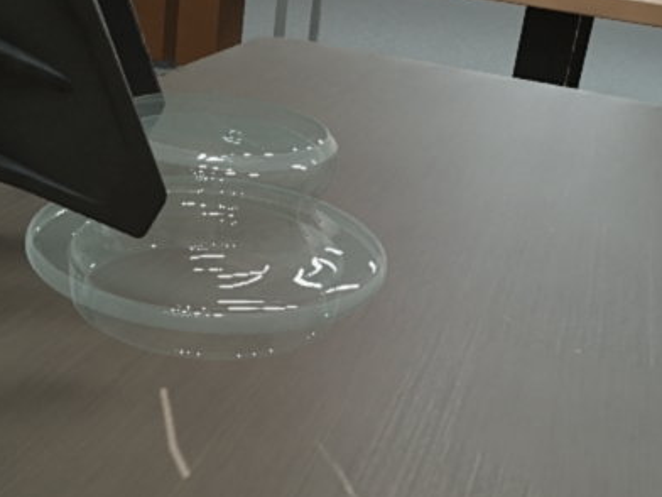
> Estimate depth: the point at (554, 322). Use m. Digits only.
0.28
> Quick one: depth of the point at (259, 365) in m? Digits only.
0.23
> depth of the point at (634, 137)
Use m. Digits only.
0.50
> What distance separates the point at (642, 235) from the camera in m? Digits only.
0.36
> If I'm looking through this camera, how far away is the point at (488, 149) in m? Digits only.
0.44
